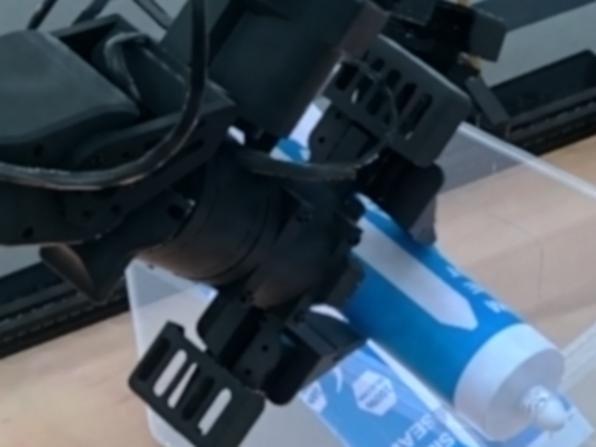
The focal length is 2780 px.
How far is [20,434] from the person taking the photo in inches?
57.29

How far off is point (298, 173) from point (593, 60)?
1173 mm

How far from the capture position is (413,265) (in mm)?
1179

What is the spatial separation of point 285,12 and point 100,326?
535mm

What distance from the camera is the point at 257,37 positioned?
1019 millimetres

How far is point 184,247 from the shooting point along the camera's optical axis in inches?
40.78

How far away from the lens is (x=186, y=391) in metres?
1.148

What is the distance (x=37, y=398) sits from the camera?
147.8 cm

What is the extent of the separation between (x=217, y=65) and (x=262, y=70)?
0.054 ft

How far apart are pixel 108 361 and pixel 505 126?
11.07 inches

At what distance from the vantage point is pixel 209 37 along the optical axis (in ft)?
3.331

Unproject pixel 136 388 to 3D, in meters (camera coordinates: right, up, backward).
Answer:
(-0.067, -0.068, -1.149)

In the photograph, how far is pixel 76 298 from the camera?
1511mm

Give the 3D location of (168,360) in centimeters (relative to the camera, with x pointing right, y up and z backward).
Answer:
(-5.3, -5.6, -114.5)

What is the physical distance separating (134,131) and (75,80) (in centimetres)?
2.9

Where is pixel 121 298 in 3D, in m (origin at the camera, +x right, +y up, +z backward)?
(-0.097, -0.041, -1.531)

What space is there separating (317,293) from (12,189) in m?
0.189

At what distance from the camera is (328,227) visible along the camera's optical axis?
3.624ft
